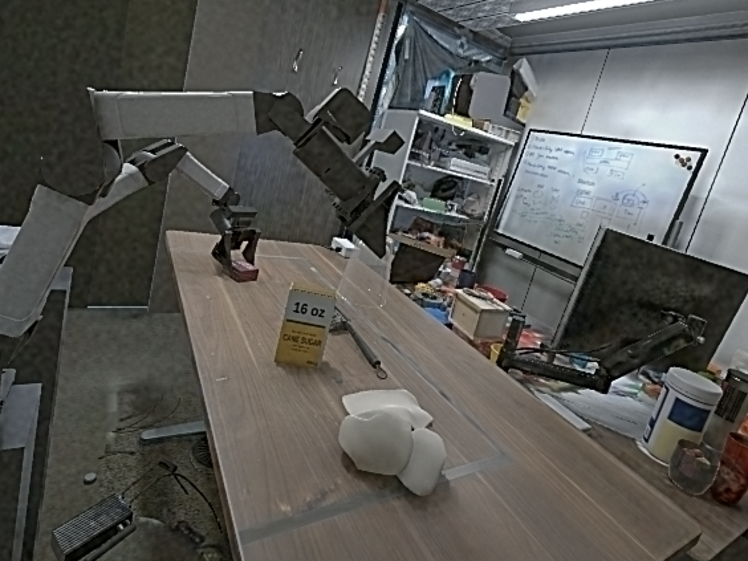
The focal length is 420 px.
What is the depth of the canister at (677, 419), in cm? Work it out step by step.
True size: about 22.6 cm
Edge pixels: (660, 459), (698, 375)
Size in the image = sqrt((698 - 660)^2 + (459 - 375)^2) = 92 px
Depth = focal length * true size / size in the image = 420 * 22.6 / 92 = 103.2 cm
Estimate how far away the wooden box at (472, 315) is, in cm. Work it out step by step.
True size: about 18.3 cm
Edge pixels: (451, 310), (506, 324)
Size in the image = sqrt((506 - 451)^2 + (324 - 310)^2) = 57 px
Depth = focal length * true size / size in the image = 420 * 18.3 / 57 = 134.8 cm
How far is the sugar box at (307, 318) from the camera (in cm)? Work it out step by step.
True size: about 17.4 cm
Edge pixels: (297, 365), (315, 285)
Size in the image = sqrt((315 - 297)^2 + (365 - 285)^2) = 82 px
Depth = focal length * true size / size in the image = 420 * 17.4 / 82 = 89.1 cm
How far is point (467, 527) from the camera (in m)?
0.590
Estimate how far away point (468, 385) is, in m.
0.982
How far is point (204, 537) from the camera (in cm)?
136.0
